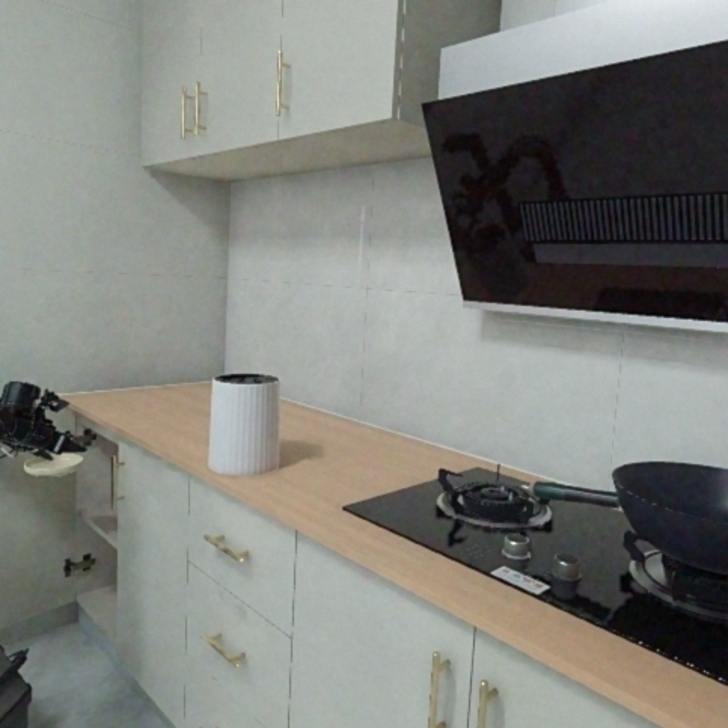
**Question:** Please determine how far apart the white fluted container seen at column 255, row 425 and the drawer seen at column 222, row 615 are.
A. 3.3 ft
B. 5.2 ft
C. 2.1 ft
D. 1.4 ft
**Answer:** D

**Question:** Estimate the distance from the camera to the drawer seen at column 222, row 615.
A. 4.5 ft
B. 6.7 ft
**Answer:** A

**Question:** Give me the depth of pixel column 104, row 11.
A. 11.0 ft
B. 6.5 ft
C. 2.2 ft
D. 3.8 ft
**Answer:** B

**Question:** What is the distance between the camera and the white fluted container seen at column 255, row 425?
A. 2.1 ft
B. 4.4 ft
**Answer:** B

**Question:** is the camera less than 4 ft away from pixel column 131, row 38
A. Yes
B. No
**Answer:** B

